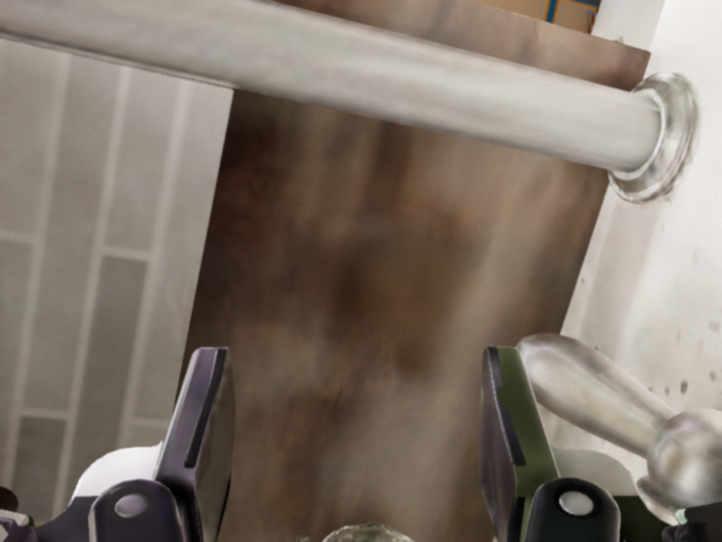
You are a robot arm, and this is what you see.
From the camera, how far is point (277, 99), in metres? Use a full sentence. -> Point (277, 99) appears at a camera distance of 0.263 metres.
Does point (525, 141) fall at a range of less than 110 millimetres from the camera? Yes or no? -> No
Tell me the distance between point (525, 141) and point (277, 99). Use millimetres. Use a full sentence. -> The straight-line distance between point (525, 141) and point (277, 99) is 82 millimetres.
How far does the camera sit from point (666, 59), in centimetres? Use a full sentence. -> From where the picture was taken, point (666, 59) is about 28.4 centimetres away.
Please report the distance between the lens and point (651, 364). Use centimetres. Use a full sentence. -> Seen from the camera, point (651, 364) lies at a depth of 26.7 centimetres.
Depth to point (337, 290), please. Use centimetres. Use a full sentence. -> Along the camera's viewing axis, point (337, 290) is 29.0 centimetres out.
